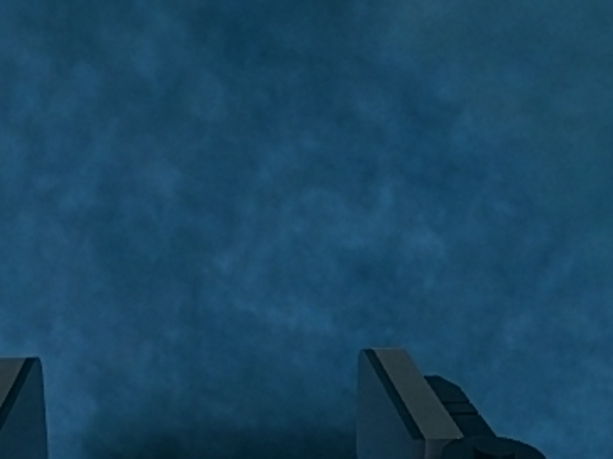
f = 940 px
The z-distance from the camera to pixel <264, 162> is 235 mm.
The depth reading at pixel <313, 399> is 259 mm.
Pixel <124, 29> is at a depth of 221 mm.
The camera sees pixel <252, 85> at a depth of 228 mm.
